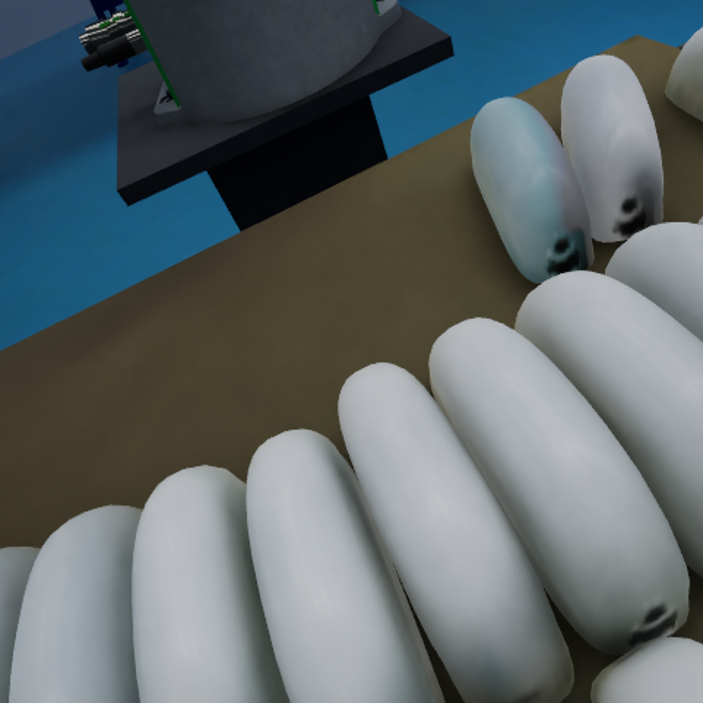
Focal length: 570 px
For this image, is the camera closer to the spot at (295, 655) or not, when compared with the spot at (456, 373)? Yes or no?

yes

For this image, is the camera closer to the spot at (440, 138) or not, when compared with the spot at (421, 509)? Yes or no?

no

please estimate depth for the spot at (288, 493)
In cm, please. Leave out the unit.

13.2

Estimate the distance from the camera to the spot at (531, 461). In cm, please. Leave out the unit.

12.1

Would you say the spot at (547, 443) sits under 20 cm away from the camera? Yes or no?

yes

Give an estimate of the distance between the spot at (295, 655) and the spot at (456, 373). In cm, please. Leave out the unit.

7.5

